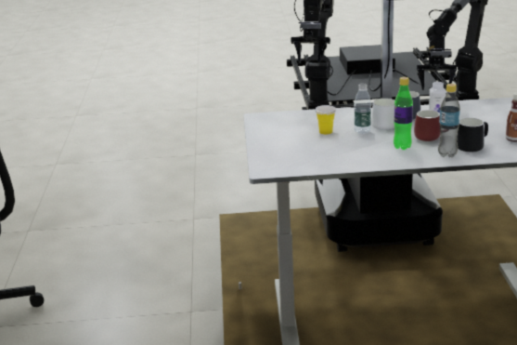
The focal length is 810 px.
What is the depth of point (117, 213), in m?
4.058
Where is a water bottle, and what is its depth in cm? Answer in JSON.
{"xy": [365, 121], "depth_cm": 285.3}
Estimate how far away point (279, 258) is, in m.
2.953
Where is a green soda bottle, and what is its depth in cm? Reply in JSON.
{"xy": [407, 103], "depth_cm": 265.2}
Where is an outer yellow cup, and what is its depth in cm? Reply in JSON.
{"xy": [328, 126], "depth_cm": 286.9}
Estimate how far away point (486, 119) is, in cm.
295.6
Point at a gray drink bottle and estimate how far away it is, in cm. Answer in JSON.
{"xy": [450, 109], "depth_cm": 257.4}
